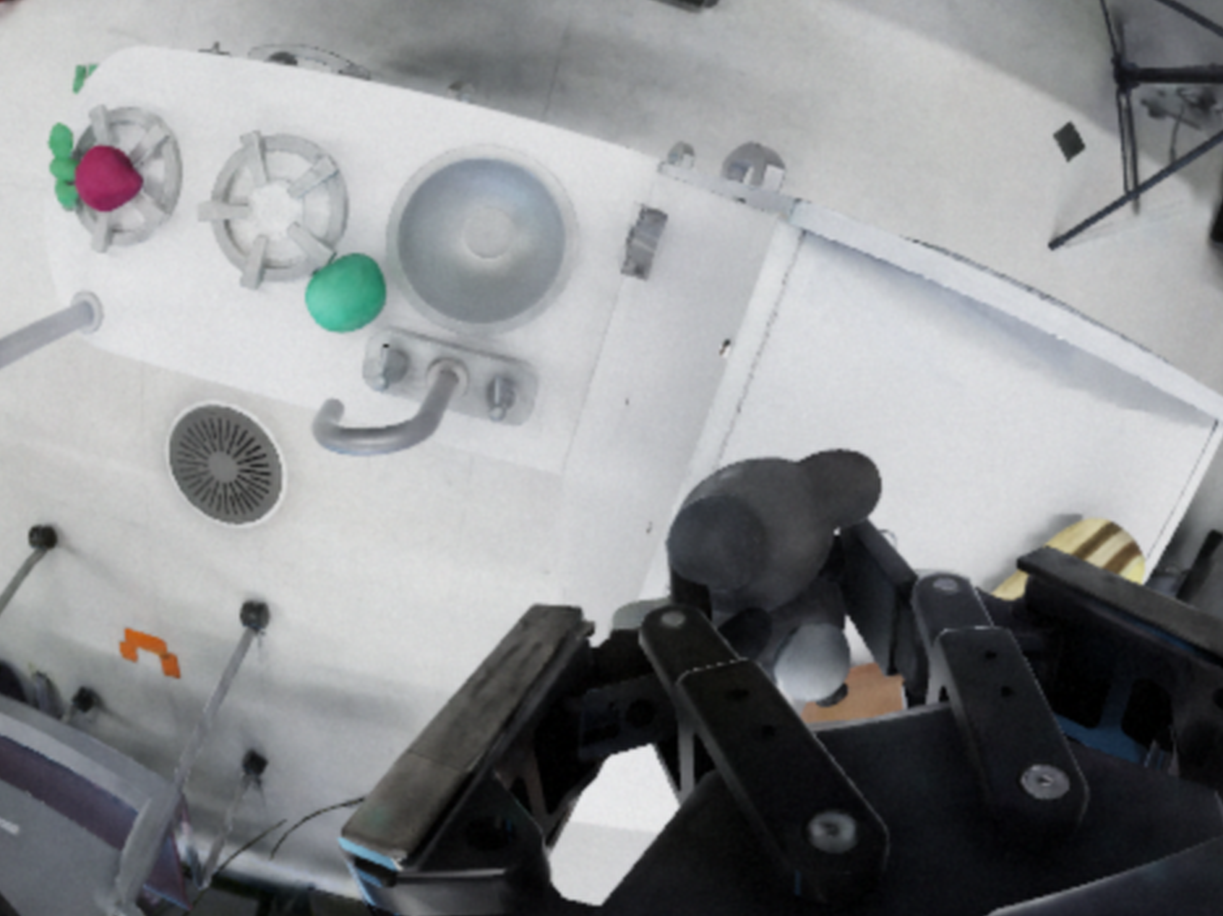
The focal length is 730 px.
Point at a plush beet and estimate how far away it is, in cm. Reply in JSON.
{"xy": [113, 170], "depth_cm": 47.8}
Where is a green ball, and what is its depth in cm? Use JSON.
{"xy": [342, 280], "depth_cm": 54.0}
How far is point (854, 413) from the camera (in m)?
0.257
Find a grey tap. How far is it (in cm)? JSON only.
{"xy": [413, 429], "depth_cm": 49.7}
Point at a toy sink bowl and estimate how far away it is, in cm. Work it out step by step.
Location: (494, 230)
Edges: (385, 241), (578, 241)
Apparent size = 578 - 385 = 193 px
Real size ≈ 16.5 cm
Depth = focal length · real size / apparent size = 730 · 16.5 / 193 = 62.4 cm
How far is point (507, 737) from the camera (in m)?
0.092
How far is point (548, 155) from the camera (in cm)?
56.5
